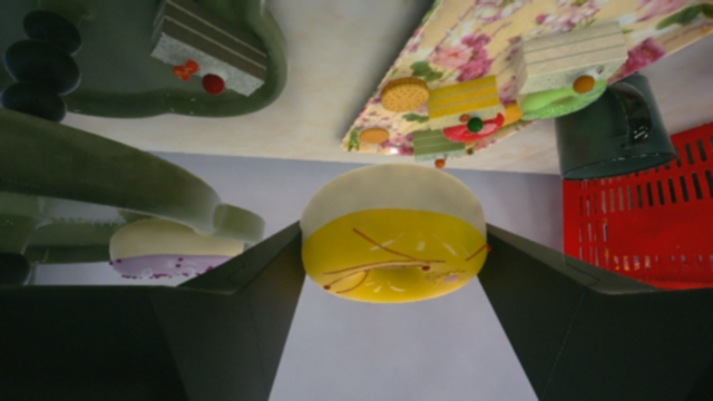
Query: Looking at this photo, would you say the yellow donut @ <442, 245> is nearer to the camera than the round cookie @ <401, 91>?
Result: Yes.
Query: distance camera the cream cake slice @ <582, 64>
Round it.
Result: 21 cm.
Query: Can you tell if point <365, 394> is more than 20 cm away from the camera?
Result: Yes.
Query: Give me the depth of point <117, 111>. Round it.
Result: 28 cm.
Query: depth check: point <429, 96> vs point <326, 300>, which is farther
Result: Point <326, 300>.
